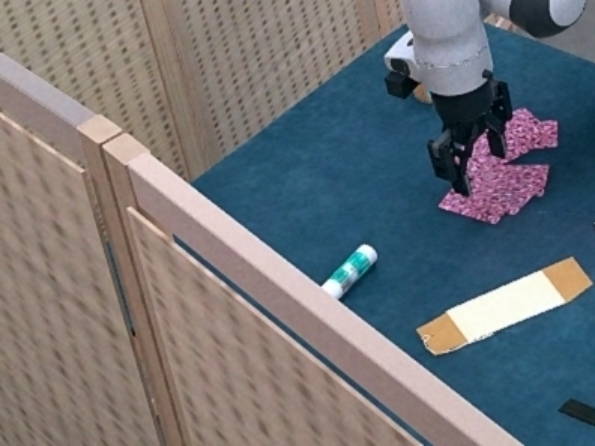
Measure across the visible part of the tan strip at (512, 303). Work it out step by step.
Physical size ≈ 21.3 cm
Edge pixels: (423, 342), (584, 273)
Size in the image = sqrt((584 - 423)^2 + (342 - 273)^2) = 175 px
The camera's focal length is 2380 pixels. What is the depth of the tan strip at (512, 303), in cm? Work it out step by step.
Distance from the camera = focal length * physical size / size in the image = 2380 * 21.3 / 175 = 289.7 cm
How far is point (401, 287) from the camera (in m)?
2.87
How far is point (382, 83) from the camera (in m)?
3.23
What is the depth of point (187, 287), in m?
1.39
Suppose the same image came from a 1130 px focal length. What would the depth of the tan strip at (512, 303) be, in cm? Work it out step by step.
Distance from the camera = focal length * physical size / size in the image = 1130 * 21.3 / 175 = 137.5 cm
